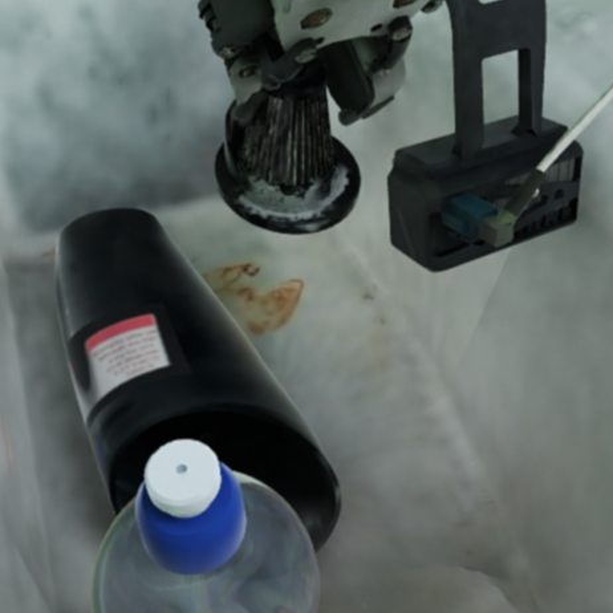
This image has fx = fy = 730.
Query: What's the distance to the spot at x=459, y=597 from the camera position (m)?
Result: 0.360 m
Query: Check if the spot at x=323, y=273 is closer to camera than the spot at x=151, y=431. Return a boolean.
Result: false
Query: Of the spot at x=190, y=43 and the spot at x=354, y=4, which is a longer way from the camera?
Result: the spot at x=190, y=43
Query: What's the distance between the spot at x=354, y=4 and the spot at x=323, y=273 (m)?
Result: 0.249 m
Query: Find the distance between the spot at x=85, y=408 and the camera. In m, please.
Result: 0.346 m
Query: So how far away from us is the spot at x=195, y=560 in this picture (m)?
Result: 0.163 m
